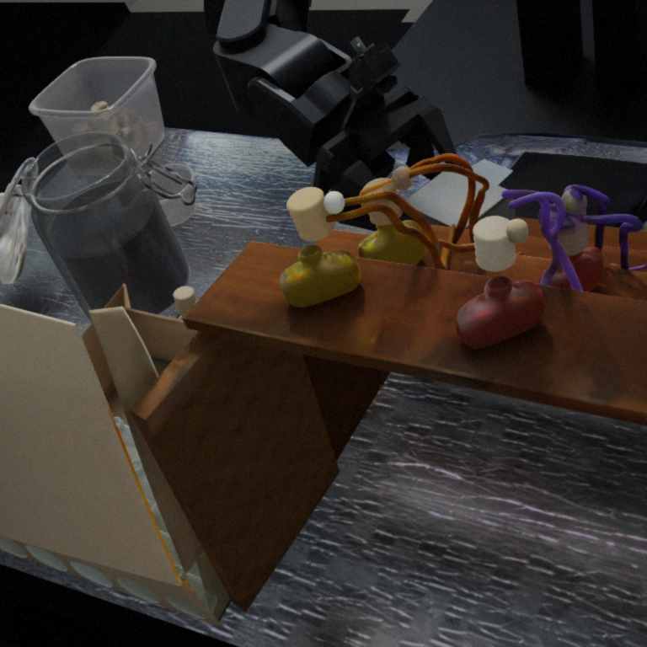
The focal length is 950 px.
**Question:** Range to the red bottle at (515, 312), in m? Tell me briefly.
**Answer:** Maybe 0.440 m.

**Question:** How much distance separates the camera from the large glass jar at (93, 221), in m? Tell me briefly.
**Answer:** Roughly 0.779 m.

**Question:** From where the camera is, is the purple cord at (526, 198) the more distant one compared to pixel (196, 387)? (Y/N)
**Answer:** N.

